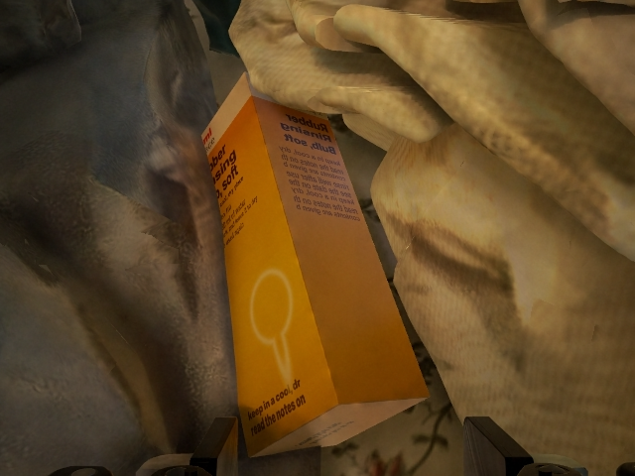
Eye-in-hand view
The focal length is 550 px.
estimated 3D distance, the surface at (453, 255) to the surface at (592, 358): 5.5 cm
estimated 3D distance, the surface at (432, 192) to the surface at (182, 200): 8.7 cm
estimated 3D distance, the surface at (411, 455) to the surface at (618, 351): 10.5 cm
